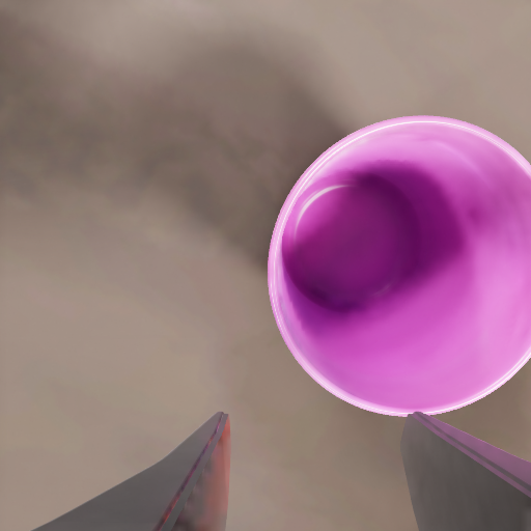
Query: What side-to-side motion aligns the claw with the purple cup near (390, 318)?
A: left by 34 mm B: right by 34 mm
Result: B: right by 34 mm
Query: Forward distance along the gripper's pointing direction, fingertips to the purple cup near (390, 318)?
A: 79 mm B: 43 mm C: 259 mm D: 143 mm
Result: A: 79 mm
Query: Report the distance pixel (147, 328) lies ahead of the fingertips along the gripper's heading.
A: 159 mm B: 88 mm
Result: B: 88 mm
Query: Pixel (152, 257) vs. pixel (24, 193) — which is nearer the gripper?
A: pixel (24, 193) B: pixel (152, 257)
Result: B: pixel (152, 257)
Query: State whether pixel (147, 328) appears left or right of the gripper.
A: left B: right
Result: A: left
